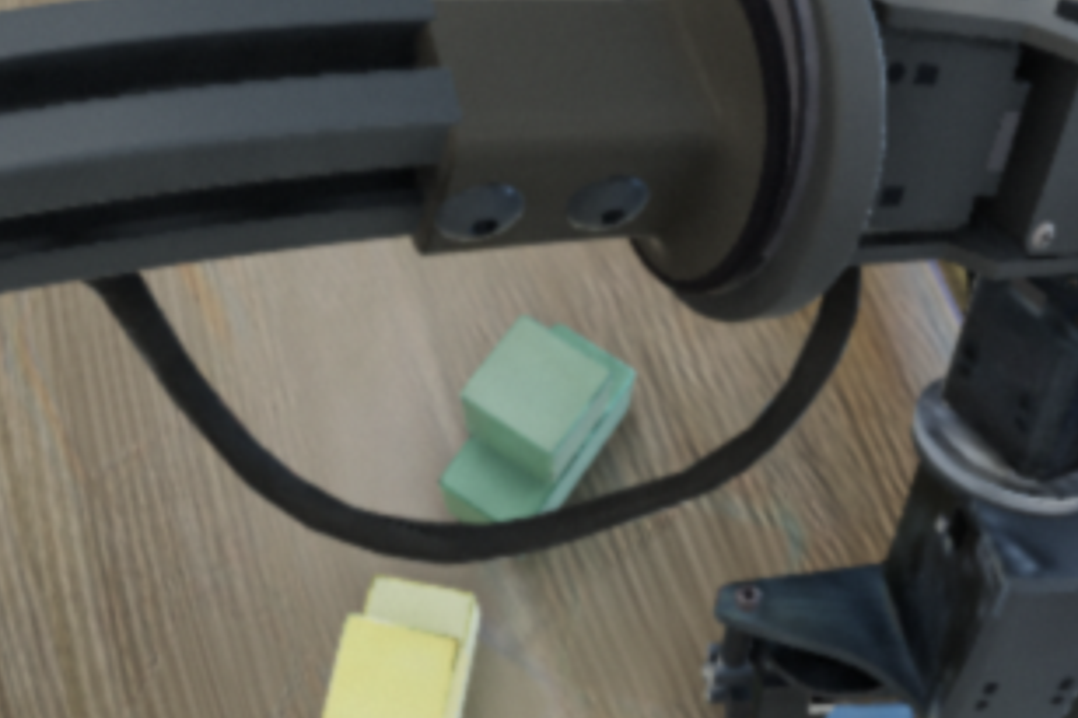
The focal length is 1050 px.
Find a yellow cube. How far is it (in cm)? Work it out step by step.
Pixel: (369, 705)
Edges: (333, 671), (457, 700)
Size in the image = √((457 − 333)² + (700 − 671)²) = 127 px
Physical size ≈ 3.1 cm
Distance from the camera = focal length × physical size / size in the image = 1050 × 3.1 / 127 = 25.6 cm
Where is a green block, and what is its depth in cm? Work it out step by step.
Pixel: (540, 432)
Edges: (499, 451), (571, 343)
Size in the image = √((571 − 499)² + (451 − 343)²) = 130 px
Physical size ≈ 3.6 cm
Distance from the camera = focal length × physical size / size in the image = 1050 × 3.6 / 130 = 29.1 cm
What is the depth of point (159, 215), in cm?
9.1
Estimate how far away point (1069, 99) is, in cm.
11.8
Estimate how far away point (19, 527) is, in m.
0.295
